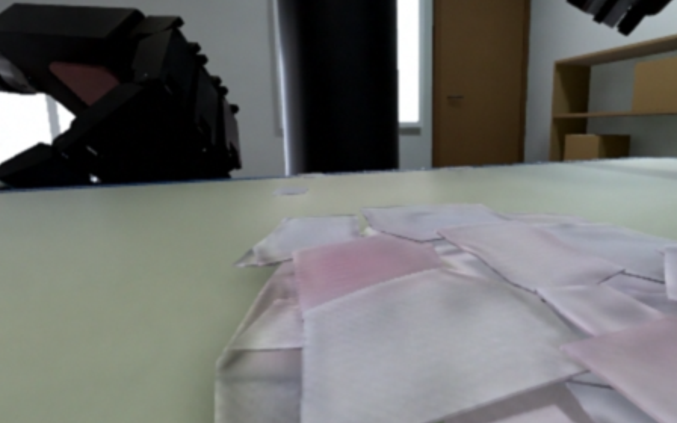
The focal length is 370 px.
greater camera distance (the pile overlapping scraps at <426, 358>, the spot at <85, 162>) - the spot at <85, 162>
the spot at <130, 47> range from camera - 28.9 centimeters
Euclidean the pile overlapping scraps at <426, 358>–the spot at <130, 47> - 32.6 centimeters
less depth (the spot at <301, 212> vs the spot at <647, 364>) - the spot at <647, 364>
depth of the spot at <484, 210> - 8.2 centimeters
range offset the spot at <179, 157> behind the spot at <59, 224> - 14.7 centimeters
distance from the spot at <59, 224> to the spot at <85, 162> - 13.4 centimeters
